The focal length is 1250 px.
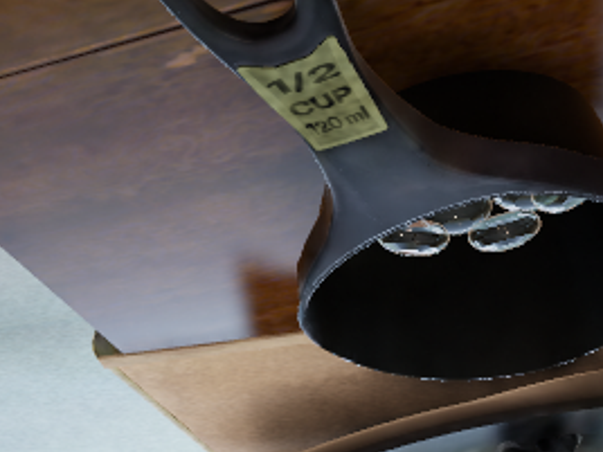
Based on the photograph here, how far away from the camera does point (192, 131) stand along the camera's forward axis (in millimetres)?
279

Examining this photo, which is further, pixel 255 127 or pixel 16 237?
pixel 16 237

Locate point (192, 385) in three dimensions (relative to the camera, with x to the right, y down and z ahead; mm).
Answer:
(-35, 51, 397)

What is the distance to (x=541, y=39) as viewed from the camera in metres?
0.261

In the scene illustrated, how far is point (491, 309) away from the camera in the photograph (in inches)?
12.36

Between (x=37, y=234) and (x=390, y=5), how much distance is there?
0.375ft

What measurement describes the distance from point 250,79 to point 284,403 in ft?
0.755

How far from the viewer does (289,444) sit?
446 millimetres

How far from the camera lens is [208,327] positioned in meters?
0.365

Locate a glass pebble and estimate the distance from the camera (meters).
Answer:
(505, 226), 0.297 meters

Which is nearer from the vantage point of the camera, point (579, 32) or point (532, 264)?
point (579, 32)

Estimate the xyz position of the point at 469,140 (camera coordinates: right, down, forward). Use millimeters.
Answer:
(31, -16, 234)

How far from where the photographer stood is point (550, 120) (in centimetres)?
25.7

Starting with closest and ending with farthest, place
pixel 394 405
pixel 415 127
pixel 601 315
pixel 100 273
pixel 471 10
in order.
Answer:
pixel 415 127
pixel 471 10
pixel 601 315
pixel 100 273
pixel 394 405

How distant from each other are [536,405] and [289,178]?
13.1cm

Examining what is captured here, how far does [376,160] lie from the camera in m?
0.224

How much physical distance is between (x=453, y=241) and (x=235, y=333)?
0.083 metres

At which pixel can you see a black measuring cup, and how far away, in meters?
(583, 273), 0.304 meters

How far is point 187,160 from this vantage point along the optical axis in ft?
0.947
